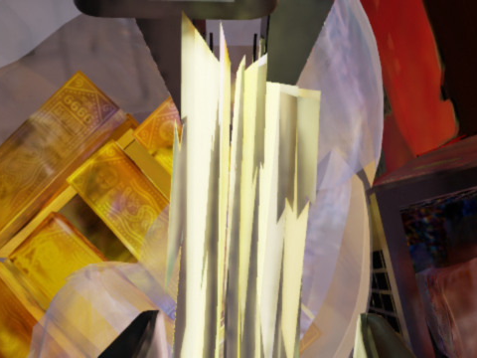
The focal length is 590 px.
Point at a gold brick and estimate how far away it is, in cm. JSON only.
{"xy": [124, 192], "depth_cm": 58.0}
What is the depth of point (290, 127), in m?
0.073
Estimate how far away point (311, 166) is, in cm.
7.8
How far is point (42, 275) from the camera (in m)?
0.569
